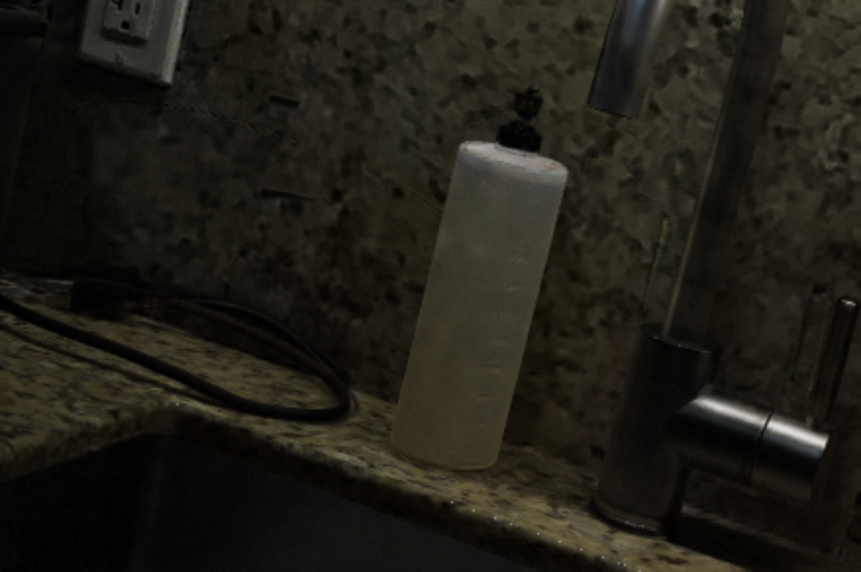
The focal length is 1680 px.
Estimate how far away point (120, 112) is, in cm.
105.5
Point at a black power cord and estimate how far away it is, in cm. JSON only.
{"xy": [85, 294], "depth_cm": 102.2}
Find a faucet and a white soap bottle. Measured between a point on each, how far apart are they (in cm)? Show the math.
Faucet: pixel (795, 475), depth ≈ 86.4 cm
White soap bottle: pixel (469, 400), depth ≈ 90.4 cm
Offset across the image ≈ 17.5 cm
Depth offset = 90.4 - 86.4 = 4.0 cm
Distance = sqrt(offset across the image^2 + depth offset^2) = sqrt(17.5^2 + 4.0^2) = 18.0 cm
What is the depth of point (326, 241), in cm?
101.7
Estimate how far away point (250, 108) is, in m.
1.027
